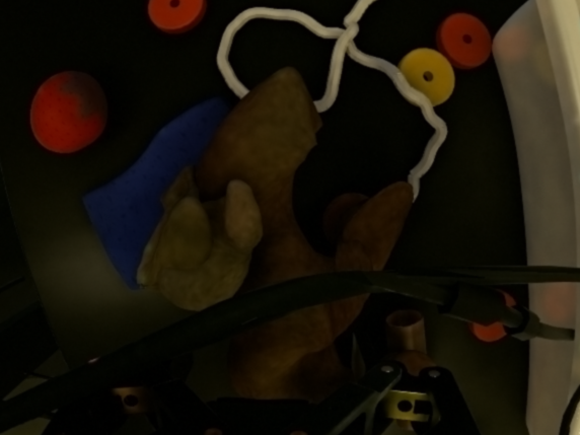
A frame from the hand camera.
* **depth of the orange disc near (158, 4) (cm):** 19.7
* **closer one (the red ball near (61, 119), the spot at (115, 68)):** red ball near (61, 119)
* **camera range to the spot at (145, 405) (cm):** 14.0
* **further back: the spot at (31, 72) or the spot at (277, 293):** spot at (31, 72)
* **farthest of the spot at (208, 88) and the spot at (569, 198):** spot at (208, 88)
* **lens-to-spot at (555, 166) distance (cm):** 16.0
